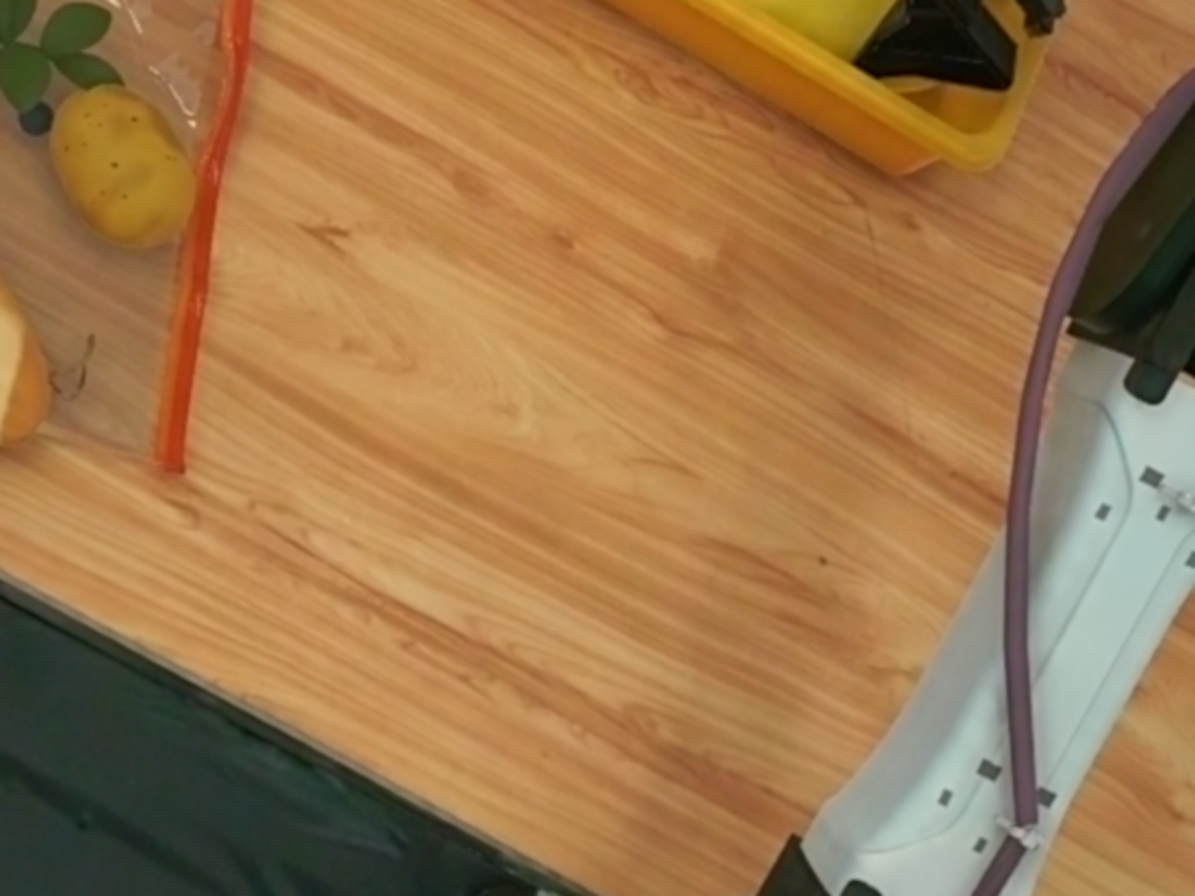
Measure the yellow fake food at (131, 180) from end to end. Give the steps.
Physical span ≈ 6.9 cm
Edges: (87, 91), (162, 241)
Span in the image = √((162 - 87)² + (241 - 91)²) = 168 px
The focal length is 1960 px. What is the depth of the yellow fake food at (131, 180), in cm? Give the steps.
Distance = focal length × physical span / span in the image = 1960 × 6.9 / 168 = 80.5 cm
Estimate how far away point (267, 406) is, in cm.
81.3
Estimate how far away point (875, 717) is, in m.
0.834
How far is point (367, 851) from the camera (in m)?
0.750
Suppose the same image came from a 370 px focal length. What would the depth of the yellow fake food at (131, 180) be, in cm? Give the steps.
Distance = focal length × physical span / span in the image = 370 × 6.9 / 168 = 15.2 cm
